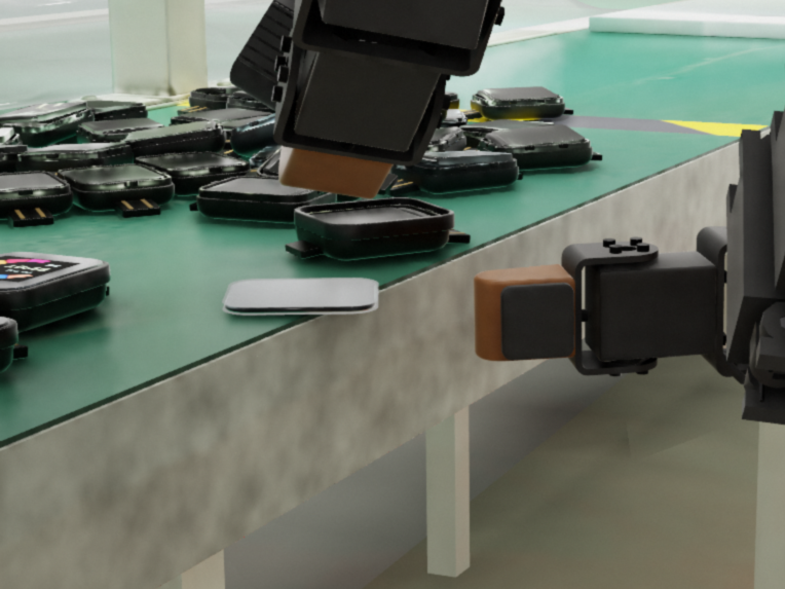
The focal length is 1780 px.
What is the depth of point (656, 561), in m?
2.34
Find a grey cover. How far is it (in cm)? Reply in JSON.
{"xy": [328, 296], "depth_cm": 48.1}
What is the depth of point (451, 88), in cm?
99.3
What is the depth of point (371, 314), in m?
0.50
